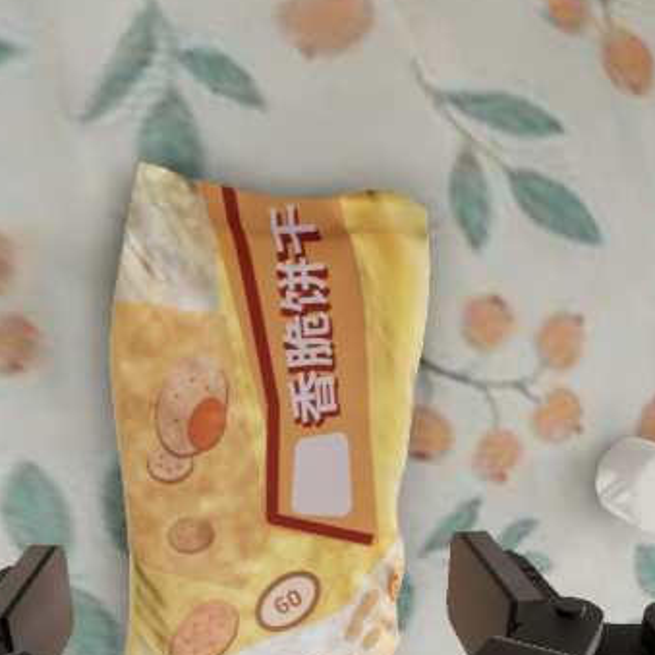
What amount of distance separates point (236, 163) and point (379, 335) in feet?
0.215

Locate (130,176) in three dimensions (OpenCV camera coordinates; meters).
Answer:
(-0.056, -0.045, 0.188)

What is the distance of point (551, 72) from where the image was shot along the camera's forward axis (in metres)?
0.224

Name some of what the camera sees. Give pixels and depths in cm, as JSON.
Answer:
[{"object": "yellow snack packet", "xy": [252, 476], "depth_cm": 18.5}]

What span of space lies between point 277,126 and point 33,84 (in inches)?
2.90

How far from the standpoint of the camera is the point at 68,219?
18.4cm

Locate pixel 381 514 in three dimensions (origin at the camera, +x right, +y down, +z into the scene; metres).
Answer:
(0.017, 0.055, 0.196)

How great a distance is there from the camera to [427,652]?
0.741 feet

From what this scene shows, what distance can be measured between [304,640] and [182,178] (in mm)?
141

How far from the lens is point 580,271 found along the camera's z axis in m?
0.231

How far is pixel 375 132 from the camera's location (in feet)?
0.681

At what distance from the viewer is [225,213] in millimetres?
186

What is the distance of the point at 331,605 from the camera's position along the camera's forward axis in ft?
0.633

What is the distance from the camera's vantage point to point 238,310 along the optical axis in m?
0.182
